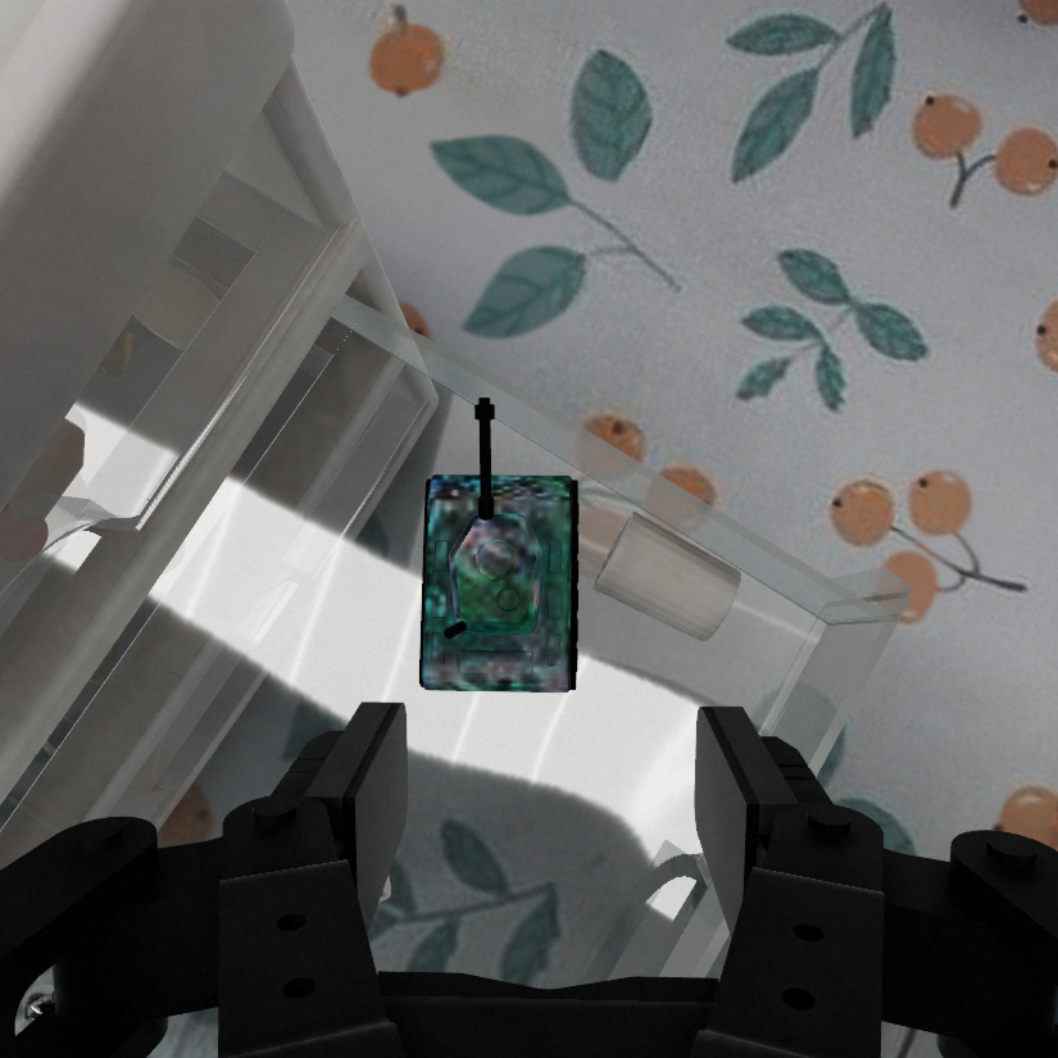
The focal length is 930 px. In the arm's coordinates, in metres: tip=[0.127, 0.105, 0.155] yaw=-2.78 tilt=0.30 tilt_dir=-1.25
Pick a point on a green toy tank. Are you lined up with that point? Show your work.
Green toy tank: at (475, 639)
Where the gripper would land: (548, 733)
Gap right in the image: about -0.016 m
Gap up in the image: about 0.021 m
Image right, in the arm's axes = (cos(yaw), sin(yaw)) = (cos(-2.78), sin(-2.78)) = (-0.935, -0.354)
Image up, in the arm's axes = (-sin(yaw), cos(yaw)) = (0.354, -0.935)
Move = gap right * image right + gap up * image up = -0.016 * (-0.935, -0.354) + 0.021 * (0.354, -0.935) = (0.022, -0.014) m
Goal = tip + move = (0.127, 0.105) + (0.022, -0.014) = (0.149, 0.091) m
Length of the move = sqrt(0.022^2 + (-0.014)^2) = 0.026 m
Lined up (within 0.02 m)? 0.026 >= 0.02, so no
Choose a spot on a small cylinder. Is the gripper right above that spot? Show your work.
Small cylinder: at (661, 568)
Where the gripper would land: (548, 733)
Gap right in the image: about 0.024 m
Gap up in the image: about 0.036 m
Image right, in the arm's axes = (cos(yaw), sin(yaw)) = (cos(-2.78), sin(-2.78)) = (-0.935, -0.354)
Image up, in the arm's axes = (-sin(yaw), cos(yaw)) = (0.354, -0.935)
Move = gap right * image right + gap up * image up = 0.024 * (-0.935, -0.354) + 0.036 * (0.354, -0.935) = (-0.010, -0.042) m
Goal = tip + move = (0.127, 0.105) + (-0.010, -0.042) = (0.117, 0.063) m
Length of the move = sqrt((-0.010)^2 + (-0.042)^2) = 0.043 m
Lined up (within 0.02 m)? 0.043 >= 0.02, so no
